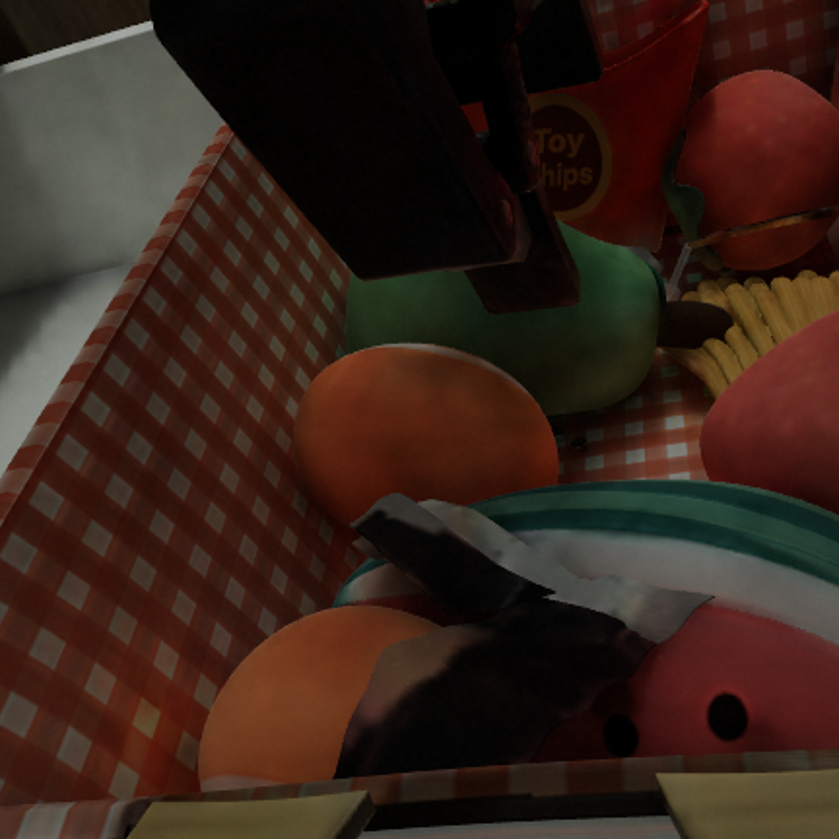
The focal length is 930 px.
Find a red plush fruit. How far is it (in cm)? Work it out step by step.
Pixel: (768, 171)
Opposite edges: (737, 76), (770, 219)
Apparent size = sqrt((770 - 737)^2 + (219 - 76)^2) = 147 px
Physical size ≈ 4.2 cm
Depth = focal length * physical size / apparent size = 930 * 4.2 / 147 = 26.6 cm
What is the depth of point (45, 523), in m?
0.147
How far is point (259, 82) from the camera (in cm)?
11.5
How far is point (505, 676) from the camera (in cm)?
13.4
